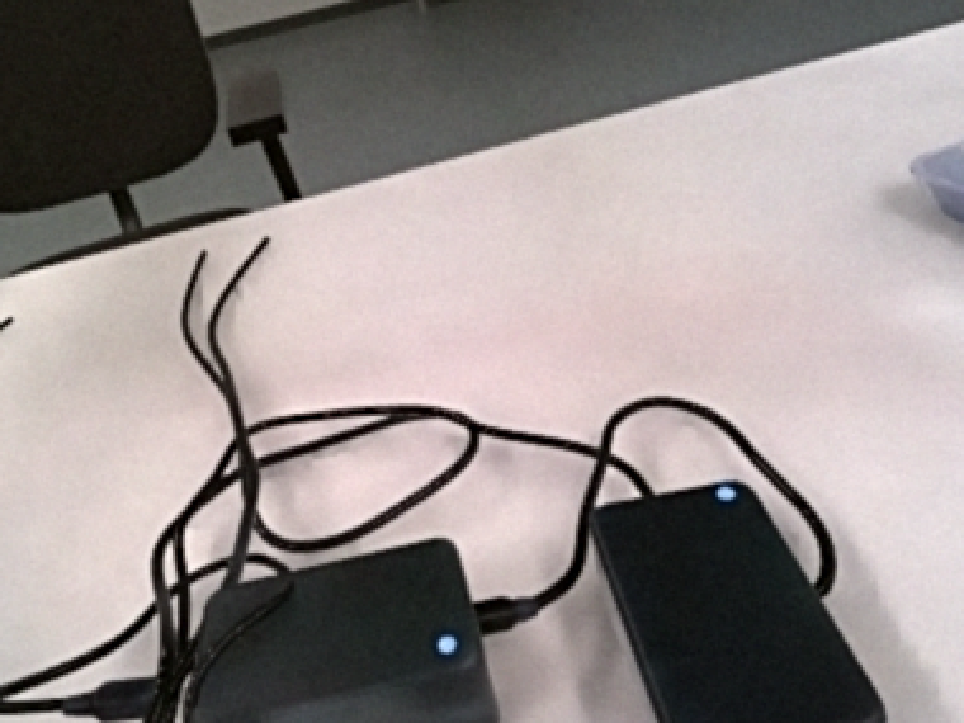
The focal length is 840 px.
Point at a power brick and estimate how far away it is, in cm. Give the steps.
Location: (744, 594)
Opposite edges: (637, 690), (834, 620)
Size in pixels = sqrt((834 - 637)^2 + (690 - 620)^2) = 209 px
Real size: about 5.3 cm
Depth = focal length * real size / size in pixels = 840 * 5.3 / 209 = 21.3 cm
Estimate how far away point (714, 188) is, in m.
0.52
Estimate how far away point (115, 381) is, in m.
0.47
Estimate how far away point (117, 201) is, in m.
1.43
